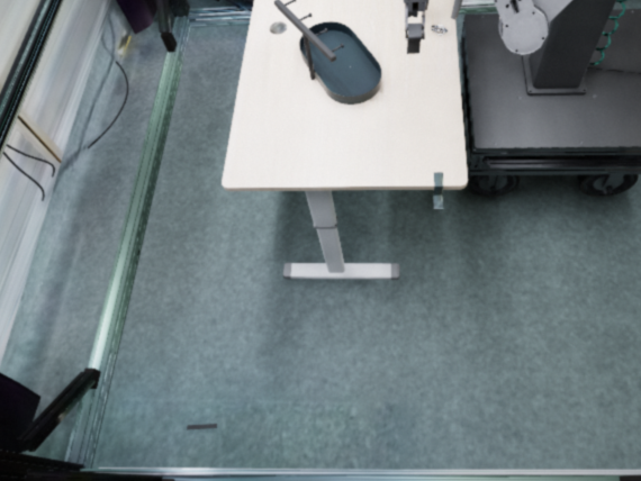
Question: Depth-wise, the point at (256, 247) or the dark oval tray located at (353, 80): which comes first?
Answer: the dark oval tray located at (353, 80)

Question: Work out how far the point at (276, 181) is from the camera's viewpoint. (in metres)
Answer: ~1.31 m

Question: Now determine: the point at (631, 29) or the point at (128, 187), which is farther from the camera?
Answer: the point at (128, 187)

Question: How far is the point at (454, 212) from me, looking through this camera in metres?
Answer: ~1.92 m

Question: What depth does the camera see the point at (547, 323) at in metres?
Answer: ~1.70 m

Question: Give the depth of the point at (173, 5) relative to the camera. (in metres)
Answer: ~2.45 m

